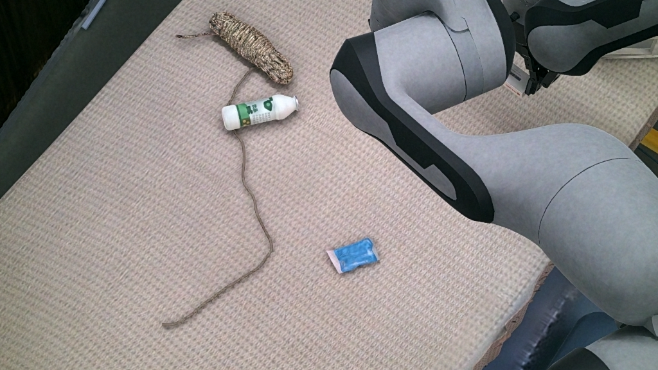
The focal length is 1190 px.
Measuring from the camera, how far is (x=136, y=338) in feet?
5.481

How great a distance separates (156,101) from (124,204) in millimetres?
176

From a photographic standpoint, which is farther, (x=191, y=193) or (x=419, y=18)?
(x=191, y=193)

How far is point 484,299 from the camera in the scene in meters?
1.682

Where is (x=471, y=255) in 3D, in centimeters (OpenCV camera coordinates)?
(20.5, 10.1, 171.0)

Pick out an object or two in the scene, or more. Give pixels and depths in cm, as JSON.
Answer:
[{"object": "blue packet", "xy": [366, 248], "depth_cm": 170.5}, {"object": "thin cord", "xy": [247, 274], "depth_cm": 169.9}, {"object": "camouflage rope", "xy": [262, 58], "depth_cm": 181.5}]

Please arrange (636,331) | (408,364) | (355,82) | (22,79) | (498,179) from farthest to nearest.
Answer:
(22,79), (408,364), (355,82), (498,179), (636,331)

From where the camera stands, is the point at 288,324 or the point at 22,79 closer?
the point at 288,324

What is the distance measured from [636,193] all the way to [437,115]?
2.918 ft

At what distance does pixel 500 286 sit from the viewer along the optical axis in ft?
5.541

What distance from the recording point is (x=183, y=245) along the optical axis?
172.6 centimetres

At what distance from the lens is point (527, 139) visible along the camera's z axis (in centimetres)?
100.0

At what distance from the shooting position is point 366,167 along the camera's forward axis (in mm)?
1771

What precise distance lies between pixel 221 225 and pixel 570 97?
0.563 m

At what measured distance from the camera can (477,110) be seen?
5.933 feet

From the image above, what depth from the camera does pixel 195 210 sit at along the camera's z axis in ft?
5.739

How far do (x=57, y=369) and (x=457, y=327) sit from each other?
0.559 metres

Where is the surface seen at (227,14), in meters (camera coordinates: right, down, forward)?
(-0.158, -0.265, 1.852)
